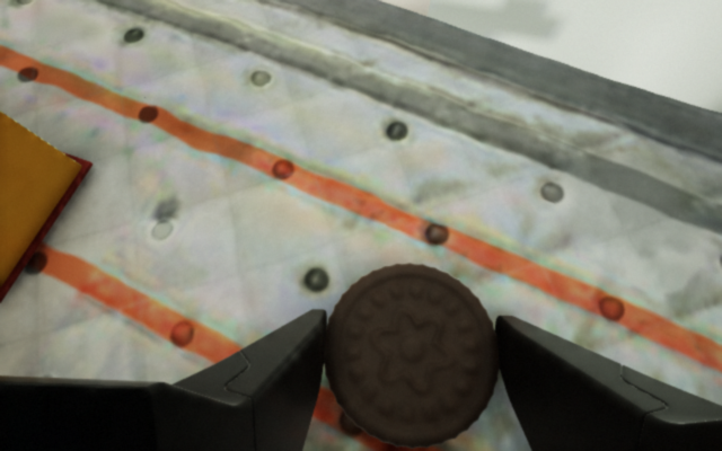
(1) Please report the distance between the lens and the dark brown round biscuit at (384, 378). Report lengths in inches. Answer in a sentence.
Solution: I'd estimate 3.9 in.
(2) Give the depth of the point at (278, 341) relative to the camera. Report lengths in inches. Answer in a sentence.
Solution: It's 3.2 in away.
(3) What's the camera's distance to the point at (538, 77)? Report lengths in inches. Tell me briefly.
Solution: 6.4 in from the camera.
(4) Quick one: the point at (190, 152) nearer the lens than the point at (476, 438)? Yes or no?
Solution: No.
